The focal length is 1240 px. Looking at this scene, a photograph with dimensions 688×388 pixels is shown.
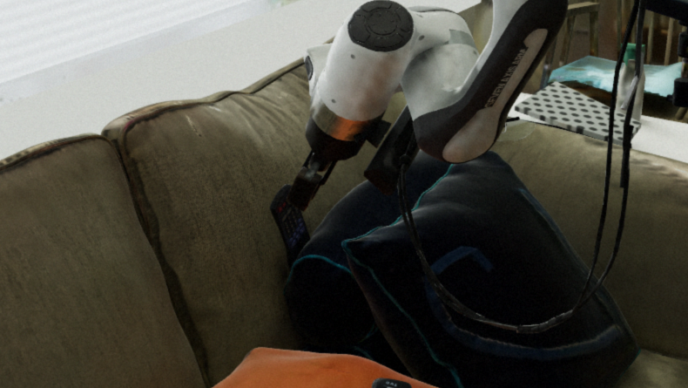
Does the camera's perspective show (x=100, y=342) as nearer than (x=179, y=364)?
Yes

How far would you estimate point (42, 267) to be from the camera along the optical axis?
4.795 feet

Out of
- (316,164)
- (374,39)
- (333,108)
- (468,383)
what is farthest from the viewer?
(468,383)

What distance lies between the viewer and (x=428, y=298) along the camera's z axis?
5.325 feet

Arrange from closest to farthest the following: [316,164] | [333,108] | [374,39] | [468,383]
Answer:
[374,39] → [333,108] → [316,164] → [468,383]

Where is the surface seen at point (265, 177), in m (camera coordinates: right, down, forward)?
(-0.114, -0.024, 1.801)

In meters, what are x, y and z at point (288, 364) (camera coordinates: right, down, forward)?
(-0.068, 0.209, 1.517)

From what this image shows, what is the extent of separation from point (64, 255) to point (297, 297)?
373 millimetres

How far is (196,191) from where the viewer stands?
171.1 centimetres

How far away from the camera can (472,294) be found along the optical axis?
5.378 feet

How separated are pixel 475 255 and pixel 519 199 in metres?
0.19

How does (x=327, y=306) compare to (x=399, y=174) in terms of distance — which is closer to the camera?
(x=399, y=174)

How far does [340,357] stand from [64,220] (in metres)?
0.38

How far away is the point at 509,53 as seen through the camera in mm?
1274

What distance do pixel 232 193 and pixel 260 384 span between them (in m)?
0.36

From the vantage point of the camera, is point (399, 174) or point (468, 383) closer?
point (399, 174)

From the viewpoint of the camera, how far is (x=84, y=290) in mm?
1502

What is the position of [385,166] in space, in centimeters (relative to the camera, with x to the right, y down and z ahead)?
(4.9, -3.2, 145.8)

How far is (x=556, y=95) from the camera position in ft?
8.63

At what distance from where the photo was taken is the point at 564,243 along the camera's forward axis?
1838mm

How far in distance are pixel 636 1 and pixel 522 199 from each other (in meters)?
0.82

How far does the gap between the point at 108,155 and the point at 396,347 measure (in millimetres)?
466

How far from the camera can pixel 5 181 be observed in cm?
150.1
